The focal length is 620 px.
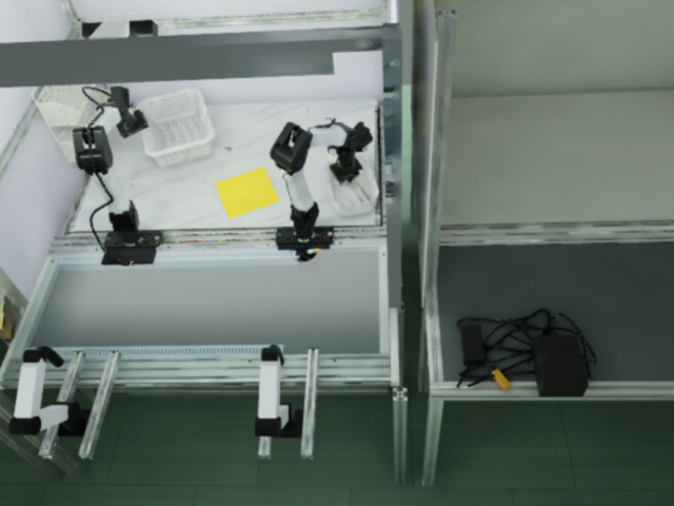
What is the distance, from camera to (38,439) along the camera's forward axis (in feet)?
7.019

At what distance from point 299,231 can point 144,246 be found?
55.3 cm

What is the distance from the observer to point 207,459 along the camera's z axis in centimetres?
248.5

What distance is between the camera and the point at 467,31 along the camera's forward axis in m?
2.398

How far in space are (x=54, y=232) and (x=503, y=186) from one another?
1.644 m

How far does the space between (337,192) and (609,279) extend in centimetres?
97.1

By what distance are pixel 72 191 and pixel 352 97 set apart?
1.195 meters

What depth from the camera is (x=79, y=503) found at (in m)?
2.414

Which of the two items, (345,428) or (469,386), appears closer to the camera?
(469,386)

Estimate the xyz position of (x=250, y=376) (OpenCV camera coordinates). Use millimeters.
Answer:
(-258, 368, 1855)

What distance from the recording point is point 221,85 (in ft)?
8.686

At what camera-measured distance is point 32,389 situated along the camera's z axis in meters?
1.547

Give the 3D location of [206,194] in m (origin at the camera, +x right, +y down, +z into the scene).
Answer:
(-0.488, -0.219, 2.345)

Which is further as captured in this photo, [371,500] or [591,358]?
[371,500]

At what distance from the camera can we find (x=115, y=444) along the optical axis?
100.59 inches

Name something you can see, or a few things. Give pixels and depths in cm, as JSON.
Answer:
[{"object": "yellow square sheet", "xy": [238, 188], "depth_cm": 235.0}, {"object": "white plastic basket", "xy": [150, 141], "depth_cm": 245.5}, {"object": "white tray", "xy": [364, 176], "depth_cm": 233.7}]

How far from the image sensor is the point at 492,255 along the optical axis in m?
2.062

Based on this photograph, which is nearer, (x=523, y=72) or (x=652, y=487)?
(x=652, y=487)
